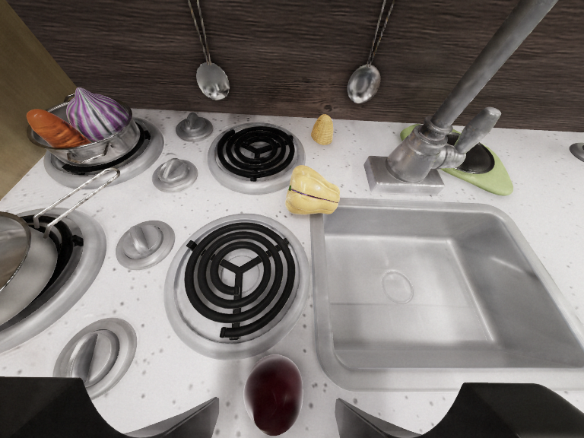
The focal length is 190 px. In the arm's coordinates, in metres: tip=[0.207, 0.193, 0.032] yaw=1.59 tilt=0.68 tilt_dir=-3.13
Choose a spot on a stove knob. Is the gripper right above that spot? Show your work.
Stove knob: pixel (96, 358)
Going straight down, the gripper lands at: (278, 392)
Error right in the image ≈ -0.134 m
Error up in the image ≈ 0.021 m
Image right, in the arm's axes = (cos(yaw), sin(yaw)) = (cos(1.59), sin(1.59)) = (-0.019, 1.000)
Image up, in the arm's axes = (-sin(yaw), cos(yaw)) = (-1.000, -0.019)
Move = error right × image right + error up × image up = -0.134 × (-0.019, 1.000) + 0.021 × (-1.000, -0.019) = (-0.018, -0.134) m
Target = tip + move = (0.207, 0.193) + (-0.018, -0.134) = (0.189, 0.059) m
Distance to move = √((-0.018)² + (-0.134)²) = 0.135 m
Lined up (within 0.02 m)? 0.135 ≥ 0.02, so no
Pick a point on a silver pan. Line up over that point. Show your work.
Silver pan: pixel (17, 263)
Going straight down, the gripper lands at: (278, 392)
Error right in the image ≈ -0.222 m
Error up in the image ≈ 0.085 m
Image right, in the arm's axes = (cos(yaw), sin(yaw)) = (cos(1.59), sin(1.59)) = (-0.019, 1.000)
Image up, in the arm's axes = (-sin(yaw), cos(yaw)) = (-1.000, -0.019)
Move = error right × image right + error up × image up = -0.222 × (-0.019, 1.000) + 0.085 × (-1.000, -0.019) = (-0.081, -0.224) m
Target = tip + move = (0.207, 0.193) + (-0.081, -0.224) = (0.126, -0.031) m
Distance to move = √((-0.081)² + (-0.224)²) = 0.238 m
Already lined up (within 0.02 m)? 0.238 ≥ 0.02, so no
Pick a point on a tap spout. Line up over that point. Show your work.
Tap spout: pixel (491, 52)
Going straight down, the gripper lands at: (278, 392)
Error right in the image ≈ 0.152 m
Error up in the image ≈ 0.226 m
Image right, in the arm's axes = (cos(yaw), sin(yaw)) = (cos(1.59), sin(1.59)) = (-0.019, 1.000)
Image up, in the arm's axes = (-sin(yaw), cos(yaw)) = (-1.000, -0.019)
Move = error right × image right + error up × image up = 0.152 × (-0.019, 1.000) + 0.226 × (-1.000, -0.019) = (-0.229, 0.148) m
Target = tip + move = (0.207, 0.193) + (-0.229, 0.148) = (-0.022, 0.341) m
Distance to move = √((-0.229)² + 0.148²) = 0.273 m
Already lined up (within 0.02 m)? 0.273 ≥ 0.02, so no
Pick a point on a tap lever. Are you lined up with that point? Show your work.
Tap lever: pixel (477, 132)
Going straight down, the gripper lands at: (278, 392)
Error right in the image ≈ 0.194 m
Error up in the image ≈ 0.220 m
Image right, in the arm's axes = (cos(yaw), sin(yaw)) = (cos(1.59), sin(1.59)) = (-0.019, 1.000)
Image up, in the arm's axes = (-sin(yaw), cos(yaw)) = (-1.000, -0.019)
Move = error right × image right + error up × image up = 0.194 × (-0.019, 1.000) + 0.220 × (-1.000, -0.019) = (-0.224, 0.190) m
Target = tip + move = (0.207, 0.193) + (-0.224, 0.190) = (-0.017, 0.383) m
Distance to move = √((-0.224)² + 0.190²) = 0.294 m
Lined up (within 0.02 m)? 0.294 ≥ 0.02, so no
